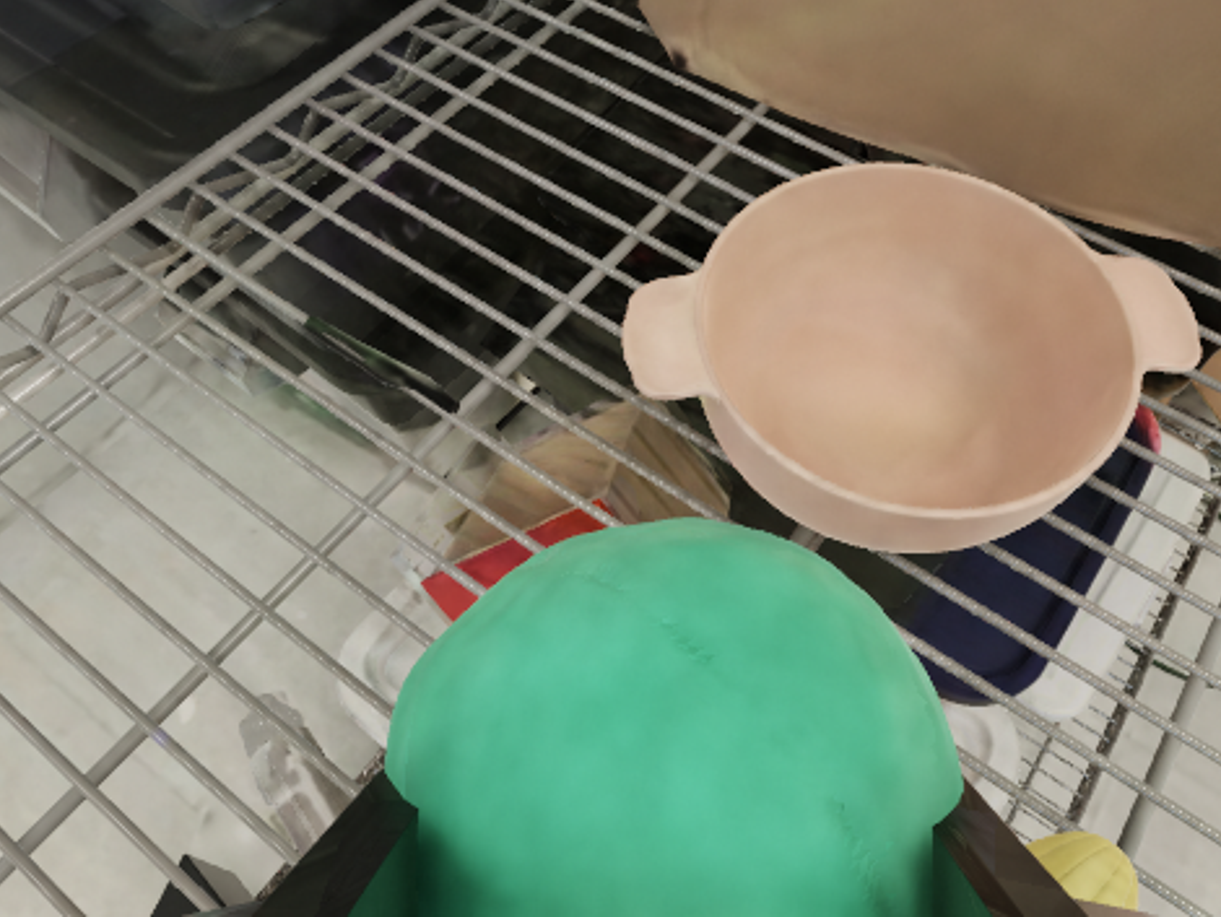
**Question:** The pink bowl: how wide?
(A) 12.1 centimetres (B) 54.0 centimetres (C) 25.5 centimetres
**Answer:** A

